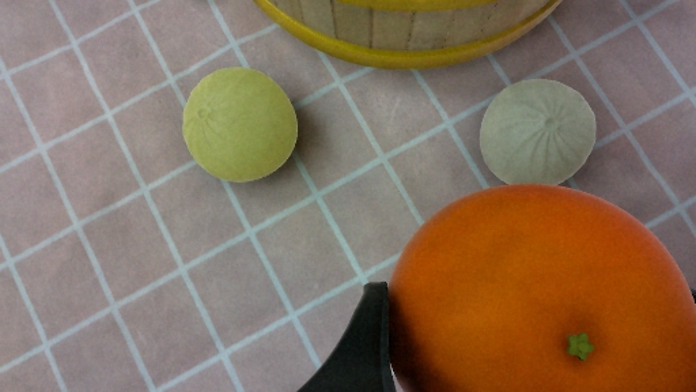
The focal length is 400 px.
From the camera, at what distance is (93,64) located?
221 millimetres

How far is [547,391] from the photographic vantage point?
3.10 inches

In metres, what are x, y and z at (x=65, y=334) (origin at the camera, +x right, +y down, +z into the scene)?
(-0.143, 0.070, 0.202)

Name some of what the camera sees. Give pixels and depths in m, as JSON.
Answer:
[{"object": "yellow bun", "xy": [241, 135], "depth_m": 0.176}, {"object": "white bun", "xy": [544, 136], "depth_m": 0.169}]

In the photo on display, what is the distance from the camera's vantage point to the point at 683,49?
21.1 centimetres

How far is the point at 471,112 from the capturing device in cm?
20.9

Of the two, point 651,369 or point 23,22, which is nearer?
point 651,369

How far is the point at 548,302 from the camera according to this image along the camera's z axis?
0.081 meters

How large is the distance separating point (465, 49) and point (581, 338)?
0.159 metres

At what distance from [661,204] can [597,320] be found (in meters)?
0.163

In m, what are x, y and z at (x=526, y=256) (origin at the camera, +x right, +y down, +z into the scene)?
(0.038, 0.013, 0.085)

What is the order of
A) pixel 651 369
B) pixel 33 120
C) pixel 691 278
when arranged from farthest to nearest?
1. pixel 33 120
2. pixel 691 278
3. pixel 651 369

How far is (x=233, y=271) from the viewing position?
0.665 feet

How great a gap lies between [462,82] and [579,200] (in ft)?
0.432

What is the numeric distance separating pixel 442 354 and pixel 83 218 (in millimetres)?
203

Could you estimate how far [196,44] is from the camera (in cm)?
21.9

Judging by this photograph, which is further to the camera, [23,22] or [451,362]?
[23,22]

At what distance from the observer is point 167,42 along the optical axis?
0.723ft
